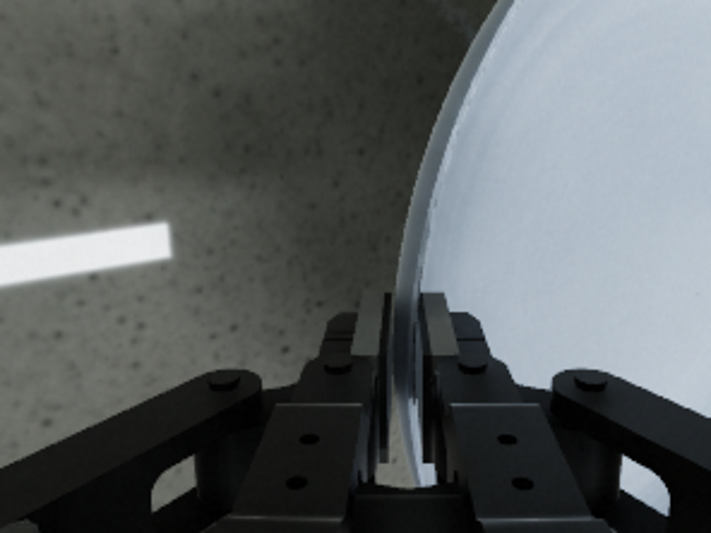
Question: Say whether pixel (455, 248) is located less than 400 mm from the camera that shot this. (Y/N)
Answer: Y

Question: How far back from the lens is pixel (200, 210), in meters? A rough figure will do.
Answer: ~0.24 m

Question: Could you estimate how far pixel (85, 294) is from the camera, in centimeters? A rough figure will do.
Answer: ~23 cm

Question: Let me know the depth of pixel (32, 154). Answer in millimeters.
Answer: ~207 mm

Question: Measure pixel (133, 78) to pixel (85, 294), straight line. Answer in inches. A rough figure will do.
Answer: ~3 in

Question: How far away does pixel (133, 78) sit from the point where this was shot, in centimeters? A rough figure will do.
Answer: ~22 cm

